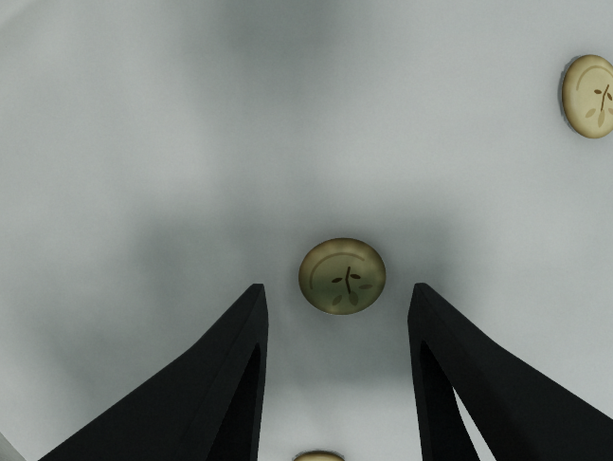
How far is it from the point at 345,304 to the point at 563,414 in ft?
0.232

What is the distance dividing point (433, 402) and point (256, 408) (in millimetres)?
41

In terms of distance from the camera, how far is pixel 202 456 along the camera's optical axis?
44mm

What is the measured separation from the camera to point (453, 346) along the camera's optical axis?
6.2cm

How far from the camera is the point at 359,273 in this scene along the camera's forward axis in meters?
0.099

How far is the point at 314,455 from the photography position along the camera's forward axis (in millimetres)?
137

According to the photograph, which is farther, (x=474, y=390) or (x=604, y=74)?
(x=604, y=74)

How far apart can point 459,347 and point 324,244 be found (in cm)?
4.8

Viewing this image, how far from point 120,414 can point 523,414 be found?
0.054m

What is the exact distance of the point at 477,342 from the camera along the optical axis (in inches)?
2.30

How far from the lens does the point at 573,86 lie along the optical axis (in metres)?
0.076

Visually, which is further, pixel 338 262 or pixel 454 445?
pixel 338 262

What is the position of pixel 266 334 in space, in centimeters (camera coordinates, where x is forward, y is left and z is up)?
(9.4, 1.1, -2.7)

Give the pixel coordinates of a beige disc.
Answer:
(344, 280)

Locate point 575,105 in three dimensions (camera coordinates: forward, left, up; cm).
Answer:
(7.8, -7.3, 3.5)

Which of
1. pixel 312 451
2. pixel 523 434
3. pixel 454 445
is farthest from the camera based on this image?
pixel 312 451

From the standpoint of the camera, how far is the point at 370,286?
10.1 cm

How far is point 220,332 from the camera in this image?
66 mm
